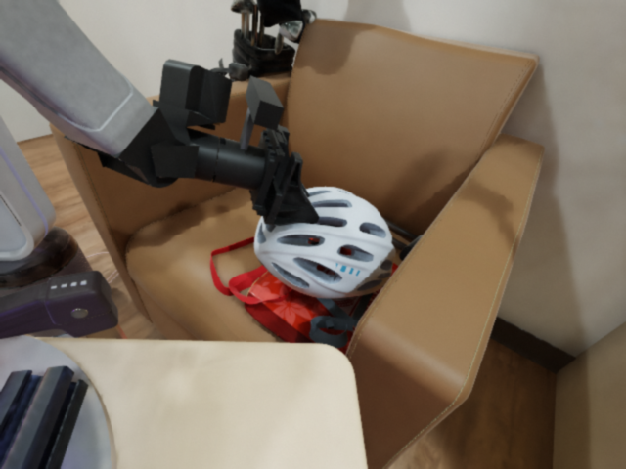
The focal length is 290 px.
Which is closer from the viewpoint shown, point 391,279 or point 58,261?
point 391,279

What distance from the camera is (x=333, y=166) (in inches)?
32.70

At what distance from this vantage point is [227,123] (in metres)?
0.73

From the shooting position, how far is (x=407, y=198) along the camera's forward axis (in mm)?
741

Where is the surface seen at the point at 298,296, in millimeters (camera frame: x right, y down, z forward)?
(-26, 113, 530)

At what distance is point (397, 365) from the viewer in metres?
0.26

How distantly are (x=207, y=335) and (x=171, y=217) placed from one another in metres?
0.31

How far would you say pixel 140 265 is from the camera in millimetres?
642

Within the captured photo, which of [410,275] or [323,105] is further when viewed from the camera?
[323,105]

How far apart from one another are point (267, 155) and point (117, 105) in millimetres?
162

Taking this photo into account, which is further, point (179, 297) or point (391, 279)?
point (179, 297)

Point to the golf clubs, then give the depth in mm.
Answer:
(290, 12), 723 mm

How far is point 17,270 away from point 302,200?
0.79 meters

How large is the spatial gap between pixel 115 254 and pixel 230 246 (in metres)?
0.30

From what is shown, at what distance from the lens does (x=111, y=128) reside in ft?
0.74

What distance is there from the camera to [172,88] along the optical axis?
29.7 centimetres

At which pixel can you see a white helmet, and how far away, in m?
(359,236), 0.427 m

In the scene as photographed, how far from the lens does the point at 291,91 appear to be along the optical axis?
0.84 metres

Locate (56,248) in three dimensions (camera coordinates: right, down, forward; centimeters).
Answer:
(-68.8, 3.8, 78.4)
